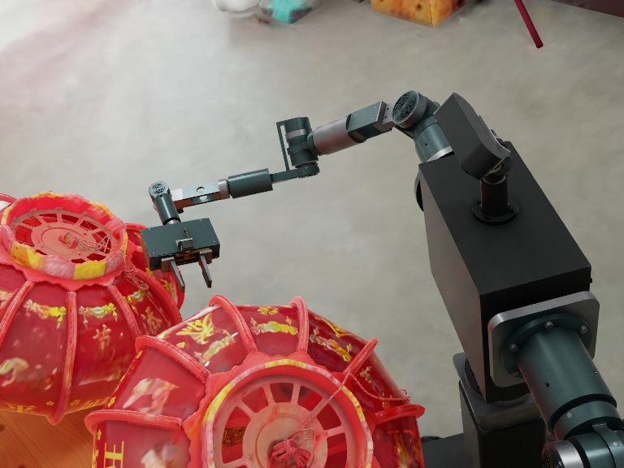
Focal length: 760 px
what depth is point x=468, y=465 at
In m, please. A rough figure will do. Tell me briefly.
About 1.7 m.

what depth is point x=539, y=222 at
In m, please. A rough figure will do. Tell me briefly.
About 1.1 m.

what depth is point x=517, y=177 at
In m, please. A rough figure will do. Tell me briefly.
About 1.2 m.

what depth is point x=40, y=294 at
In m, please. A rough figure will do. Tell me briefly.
About 1.5 m.

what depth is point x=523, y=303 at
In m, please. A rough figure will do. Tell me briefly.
About 1.1 m.

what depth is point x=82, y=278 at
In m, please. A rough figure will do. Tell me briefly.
About 1.6 m.

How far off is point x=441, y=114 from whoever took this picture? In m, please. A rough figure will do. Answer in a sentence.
It's about 1.1 m away.

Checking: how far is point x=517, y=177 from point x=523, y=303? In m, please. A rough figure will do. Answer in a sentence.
I get 0.2 m.

